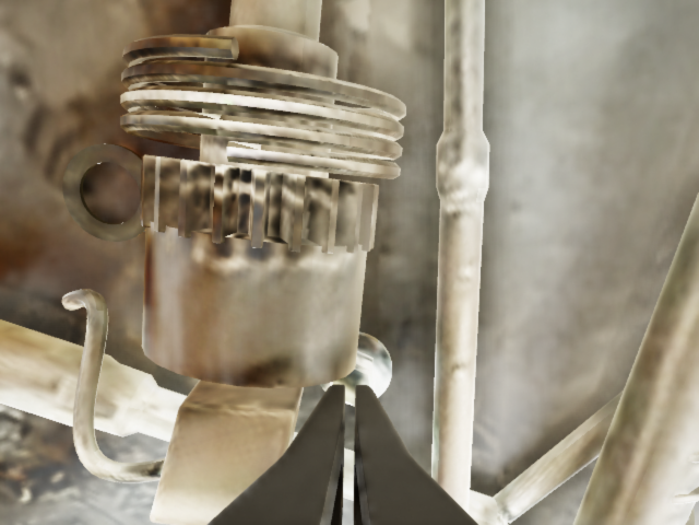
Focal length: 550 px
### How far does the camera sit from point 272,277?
8.2cm

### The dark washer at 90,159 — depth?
12.1cm

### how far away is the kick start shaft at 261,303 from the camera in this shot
8.2cm

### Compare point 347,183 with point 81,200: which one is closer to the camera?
point 347,183

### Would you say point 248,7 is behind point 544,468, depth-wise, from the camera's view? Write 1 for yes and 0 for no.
0

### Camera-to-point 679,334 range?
9.6cm

